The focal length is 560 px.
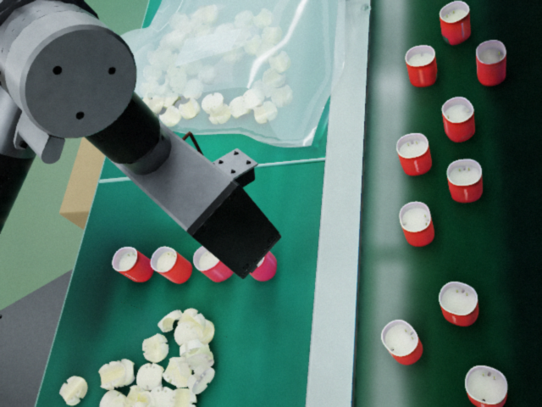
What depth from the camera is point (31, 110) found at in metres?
0.223

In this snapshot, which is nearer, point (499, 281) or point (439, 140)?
point (499, 281)

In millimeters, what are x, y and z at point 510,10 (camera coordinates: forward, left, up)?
(612, -263, 212)

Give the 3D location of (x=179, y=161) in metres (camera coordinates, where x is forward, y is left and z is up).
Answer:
(0.371, 0.061, 0.028)

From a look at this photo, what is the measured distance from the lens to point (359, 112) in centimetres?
60.9

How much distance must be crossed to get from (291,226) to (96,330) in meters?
0.239

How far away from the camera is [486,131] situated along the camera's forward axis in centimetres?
55.7

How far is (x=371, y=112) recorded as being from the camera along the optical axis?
0.615 meters

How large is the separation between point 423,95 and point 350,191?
5.41 inches

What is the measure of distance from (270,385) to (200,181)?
241mm

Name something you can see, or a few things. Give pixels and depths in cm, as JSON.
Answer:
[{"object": "belt rail", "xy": [337, 263], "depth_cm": 53.8}, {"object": "white inserts", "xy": [194, 108], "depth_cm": 69.6}, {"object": "loose white insert", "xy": [107, 376], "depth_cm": 56.0}, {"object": "red case", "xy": [420, 228], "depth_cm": 50.9}]

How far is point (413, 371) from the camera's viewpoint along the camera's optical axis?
1.571ft

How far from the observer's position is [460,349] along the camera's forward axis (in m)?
0.474

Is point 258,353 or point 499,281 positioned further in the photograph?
point 258,353

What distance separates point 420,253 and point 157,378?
0.280 metres

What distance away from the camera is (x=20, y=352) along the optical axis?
43.67 inches

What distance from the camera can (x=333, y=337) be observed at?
0.507 m

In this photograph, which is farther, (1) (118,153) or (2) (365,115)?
(2) (365,115)
